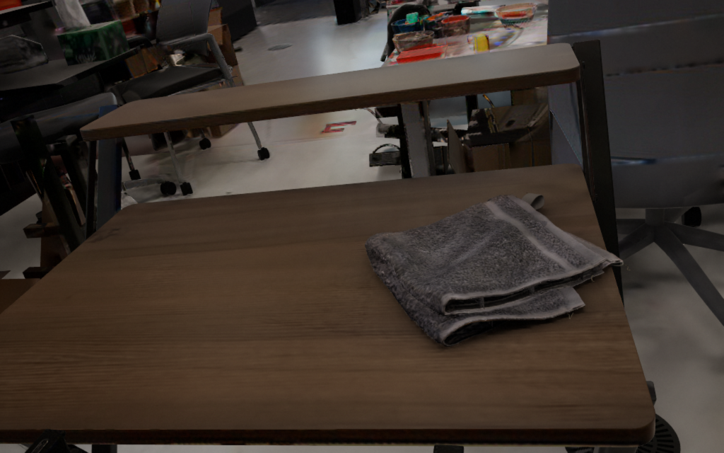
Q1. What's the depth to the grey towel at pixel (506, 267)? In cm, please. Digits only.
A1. 56.1

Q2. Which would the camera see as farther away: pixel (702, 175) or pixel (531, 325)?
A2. pixel (702, 175)

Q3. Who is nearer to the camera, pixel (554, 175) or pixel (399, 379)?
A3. pixel (399, 379)

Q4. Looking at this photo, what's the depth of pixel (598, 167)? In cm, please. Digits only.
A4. 76.8

